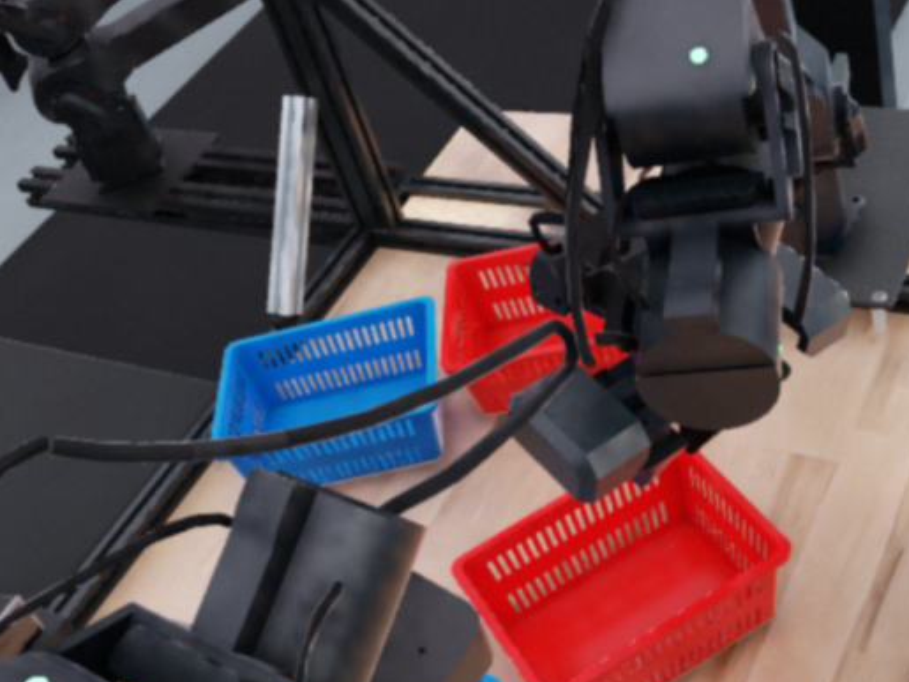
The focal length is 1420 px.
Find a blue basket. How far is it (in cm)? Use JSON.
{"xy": [255, 378], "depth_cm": 102.7}
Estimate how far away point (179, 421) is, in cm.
104.7
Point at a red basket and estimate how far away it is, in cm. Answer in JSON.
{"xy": [659, 587], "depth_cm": 81.9}
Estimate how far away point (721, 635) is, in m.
0.78
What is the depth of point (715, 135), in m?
0.57
